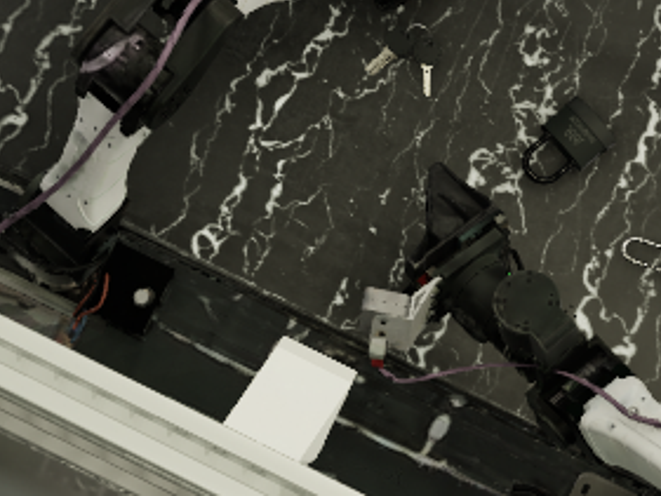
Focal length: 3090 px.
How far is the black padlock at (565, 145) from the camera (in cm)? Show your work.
Physical size ≈ 8.6 cm
Opposite edges: (529, 178), (597, 117)
Size in the image = √((597 − 529)² + (178 − 117)²) = 91 px
Depth = focal length × physical size ÷ size in the image = 3090 × 8.6 ÷ 91 = 292.0 cm
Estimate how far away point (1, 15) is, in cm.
296.3
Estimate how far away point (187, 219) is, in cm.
289.5
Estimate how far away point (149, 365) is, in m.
2.850
